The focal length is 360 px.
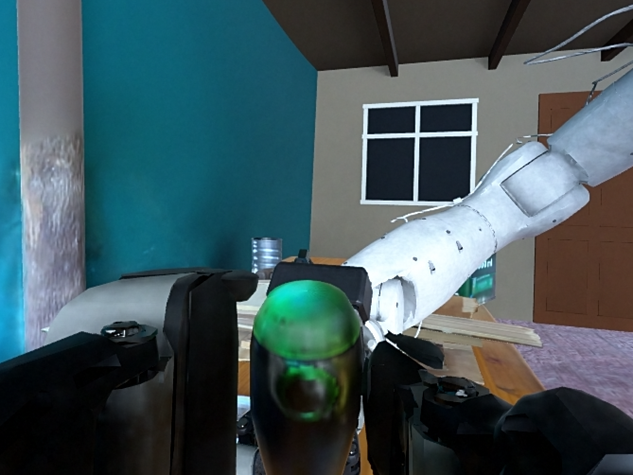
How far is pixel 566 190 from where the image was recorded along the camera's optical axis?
0.463m

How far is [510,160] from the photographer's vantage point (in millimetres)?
482

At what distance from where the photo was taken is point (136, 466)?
0.048m

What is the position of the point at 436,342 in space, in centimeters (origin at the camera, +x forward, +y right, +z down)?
(67.3, 21.5, 18.5)

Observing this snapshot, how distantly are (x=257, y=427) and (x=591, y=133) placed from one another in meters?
0.503

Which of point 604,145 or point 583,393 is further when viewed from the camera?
point 604,145

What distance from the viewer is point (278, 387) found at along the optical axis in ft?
0.246

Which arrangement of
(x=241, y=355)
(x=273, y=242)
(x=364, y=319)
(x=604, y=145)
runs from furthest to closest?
(x=273, y=242) > (x=241, y=355) > (x=604, y=145) > (x=364, y=319)

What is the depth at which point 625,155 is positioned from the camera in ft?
1.347

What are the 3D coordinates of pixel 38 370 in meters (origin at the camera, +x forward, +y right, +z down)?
(0.035, -0.026, 0.012)

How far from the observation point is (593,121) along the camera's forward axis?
41.6cm

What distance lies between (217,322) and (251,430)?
0.770ft

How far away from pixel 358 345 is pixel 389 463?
21mm

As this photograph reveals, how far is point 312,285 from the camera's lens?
0.083 meters

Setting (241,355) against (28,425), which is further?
(241,355)

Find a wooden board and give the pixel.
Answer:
[437,322]

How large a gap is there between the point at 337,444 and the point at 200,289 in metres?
0.045

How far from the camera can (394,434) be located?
7.1cm
